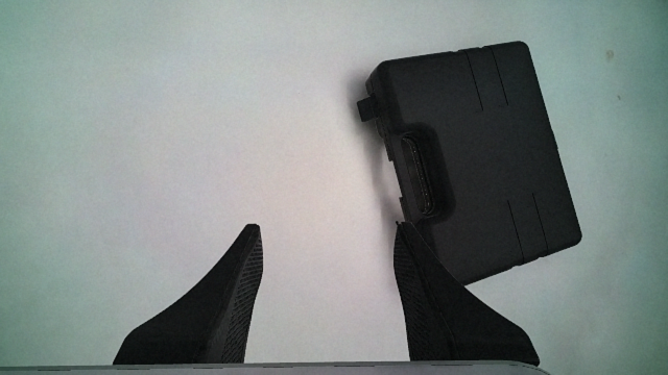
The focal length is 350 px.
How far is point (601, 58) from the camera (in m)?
0.55
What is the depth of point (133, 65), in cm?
37.5
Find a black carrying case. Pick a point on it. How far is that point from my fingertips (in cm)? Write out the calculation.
Where the fingertips would meet: at (329, 237), depth ≈ 15.6 cm
Black carrying case: at (494, 207), depth ≈ 40.1 cm
Ahead = object depth - fingertip depth = 40.1 - 15.6 = 24.5 cm
Right of the fingertips ≈ 18.6 cm
Down from the fingertips ≈ 0.1 cm
Total distance = √(ahead² + right² + down²) = √(24.5² + 18.6² + 0.1²) = 30.8 cm
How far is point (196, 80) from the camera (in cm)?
39.0
